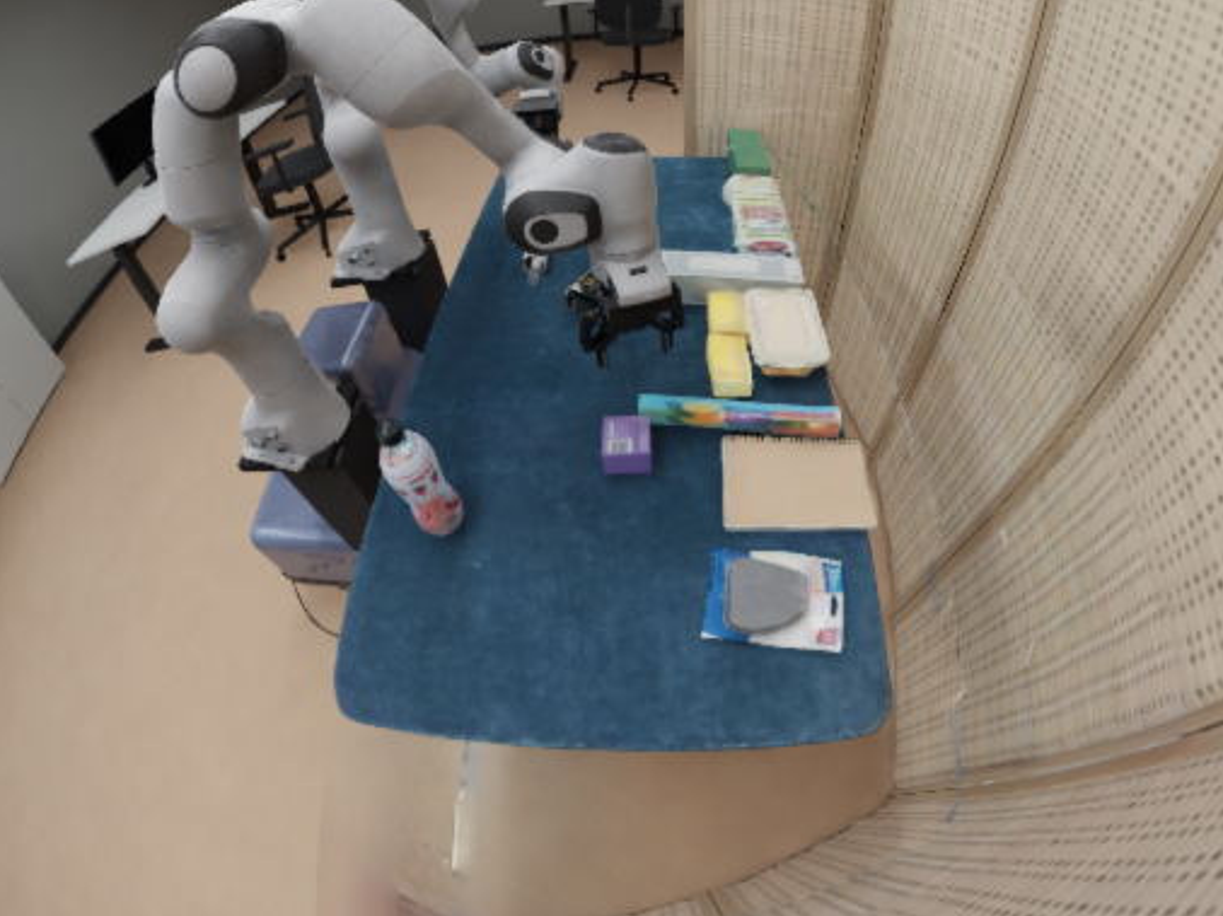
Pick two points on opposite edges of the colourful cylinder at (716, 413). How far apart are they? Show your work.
Actual size: about 29.5 cm
Endpoints: (638, 408), (840, 423)
Size in the image = sqrt((840 - 638)^2 + (423 - 408)^2) = 203 px
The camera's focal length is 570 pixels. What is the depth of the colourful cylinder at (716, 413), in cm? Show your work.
Depth = focal length * actual size / size in the image = 570 * 29.5 / 203 = 82.8 cm
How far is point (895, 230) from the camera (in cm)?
125.7
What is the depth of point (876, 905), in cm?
50.6
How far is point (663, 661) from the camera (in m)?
0.643
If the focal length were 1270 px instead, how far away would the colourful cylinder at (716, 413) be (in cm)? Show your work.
Depth = focal length * actual size / size in the image = 1270 * 29.5 / 203 = 184.6 cm
